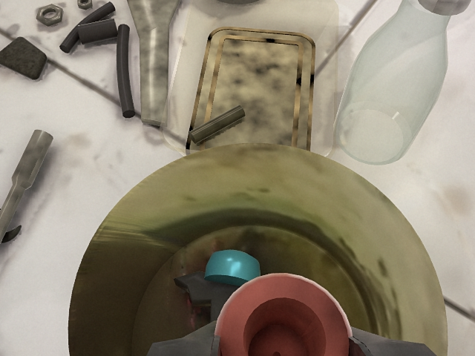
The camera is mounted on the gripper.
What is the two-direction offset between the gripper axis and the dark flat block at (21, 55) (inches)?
It's 7.3 inches to the left and 5.2 inches up in the gripper's frame.
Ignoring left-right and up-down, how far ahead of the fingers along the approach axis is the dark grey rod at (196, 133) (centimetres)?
Approximately 22.3 centimetres.
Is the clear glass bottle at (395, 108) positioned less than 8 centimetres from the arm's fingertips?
no
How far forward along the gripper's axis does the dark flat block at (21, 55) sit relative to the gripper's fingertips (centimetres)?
26.6 centimetres.
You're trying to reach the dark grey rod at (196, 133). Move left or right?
Pretty sure it's left.
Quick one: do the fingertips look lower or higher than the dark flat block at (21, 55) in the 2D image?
The fingertips are lower in the 2D image.
